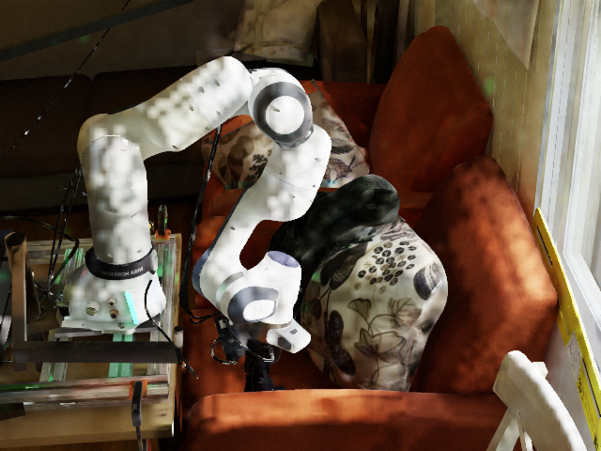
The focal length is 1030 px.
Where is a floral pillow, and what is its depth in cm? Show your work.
Pixel: (378, 307)
Endpoints: (338, 385), (406, 223)
Apparent size = sqrt((406 - 338)^2 + (385 - 223)^2) = 176 px
True size: about 39.6 cm
Distance = focal length * true size / apparent size = 1030 * 39.6 / 176 = 231.8 cm
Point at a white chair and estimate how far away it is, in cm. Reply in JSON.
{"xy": [541, 406], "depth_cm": 167.1}
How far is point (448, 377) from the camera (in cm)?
209.7
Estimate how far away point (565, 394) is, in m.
1.908
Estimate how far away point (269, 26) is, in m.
3.634
